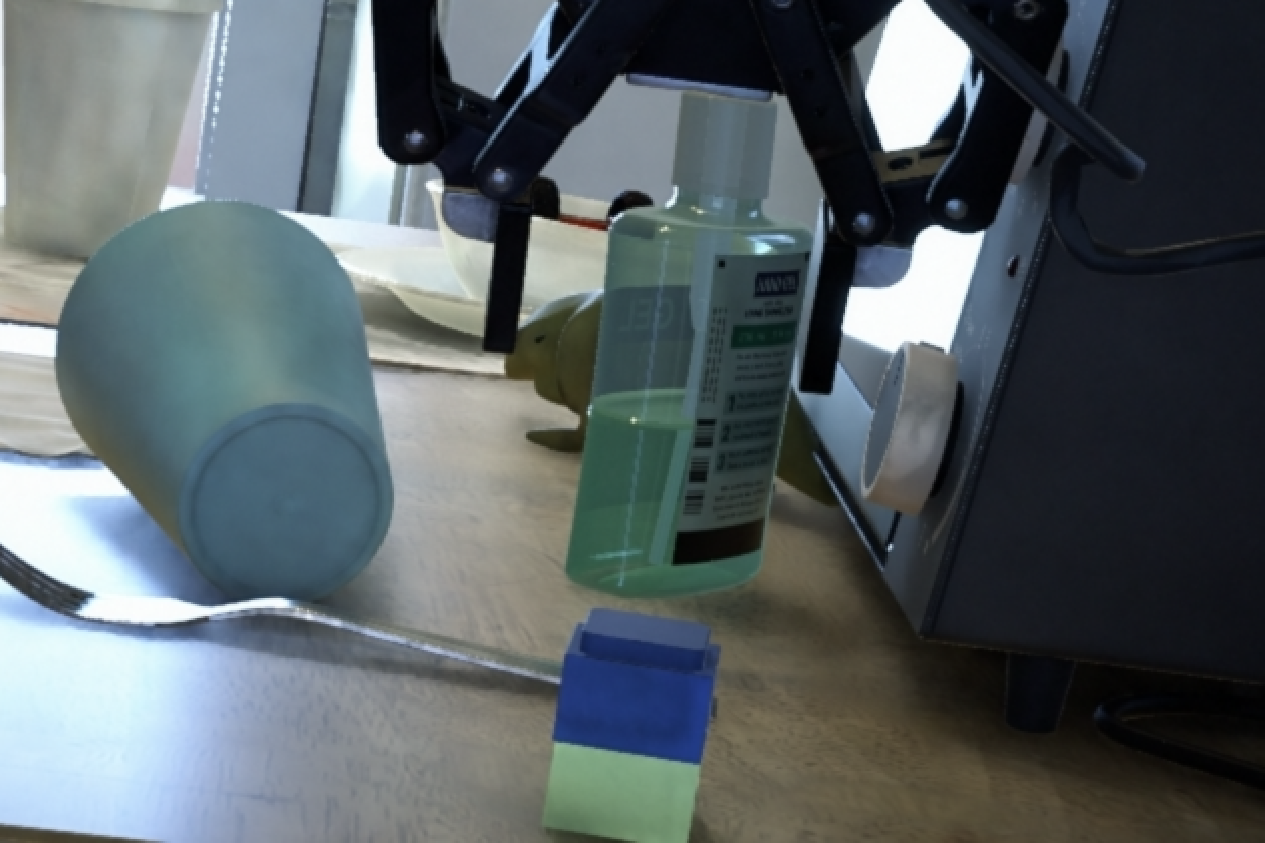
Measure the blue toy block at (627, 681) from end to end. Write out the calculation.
Actual size ≈ 3.2 cm
Endpoints: (562, 671), (712, 696)
Apparent size = √((712 - 562)² + (696 - 671)²) = 152 px
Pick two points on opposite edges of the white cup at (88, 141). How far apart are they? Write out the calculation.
Actual size ≈ 10.0 cm
Endpoints: (74, 256), (106, 4)
Apparent size = √((106 - 74)² + (256 - 4)²) = 254 px
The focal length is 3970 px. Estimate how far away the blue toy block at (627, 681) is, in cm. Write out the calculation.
Depth = focal length · actual size / apparent size = 3970 · 3.2 / 152 = 83.6 cm
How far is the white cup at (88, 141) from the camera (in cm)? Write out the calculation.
Depth = focal length · actual size / apparent size = 3970 · 10.0 / 254 = 156.3 cm
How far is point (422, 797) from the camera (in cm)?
86.1
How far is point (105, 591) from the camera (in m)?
1.011
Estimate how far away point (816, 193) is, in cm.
265.4
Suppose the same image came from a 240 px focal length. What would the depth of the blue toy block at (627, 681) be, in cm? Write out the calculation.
Depth = focal length · actual size / apparent size = 240 · 3.2 / 152 = 5.1 cm
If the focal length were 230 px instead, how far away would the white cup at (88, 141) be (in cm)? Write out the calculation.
Depth = focal length · actual size / apparent size = 230 · 10.0 / 254 = 9.1 cm
